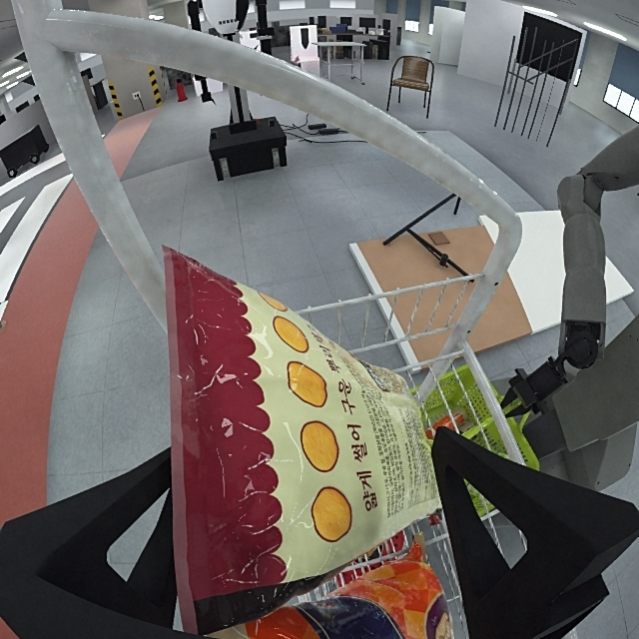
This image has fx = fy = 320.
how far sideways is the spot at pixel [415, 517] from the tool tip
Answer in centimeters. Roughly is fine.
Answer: right by 6 cm
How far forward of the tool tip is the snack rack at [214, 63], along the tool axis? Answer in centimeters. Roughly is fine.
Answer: 3 cm
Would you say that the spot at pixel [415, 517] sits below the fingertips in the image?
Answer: yes
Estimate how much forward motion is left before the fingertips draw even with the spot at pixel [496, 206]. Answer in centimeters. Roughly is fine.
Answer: 10 cm
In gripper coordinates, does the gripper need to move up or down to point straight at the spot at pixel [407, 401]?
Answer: down
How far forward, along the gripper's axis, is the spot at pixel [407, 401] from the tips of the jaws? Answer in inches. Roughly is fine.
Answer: 3 in
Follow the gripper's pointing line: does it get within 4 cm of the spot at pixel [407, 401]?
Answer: no
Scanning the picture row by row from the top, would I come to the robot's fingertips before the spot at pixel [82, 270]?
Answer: no
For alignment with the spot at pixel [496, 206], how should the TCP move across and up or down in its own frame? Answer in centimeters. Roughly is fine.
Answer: right by 12 cm, then up by 9 cm
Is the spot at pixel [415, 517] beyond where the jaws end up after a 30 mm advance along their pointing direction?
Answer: no
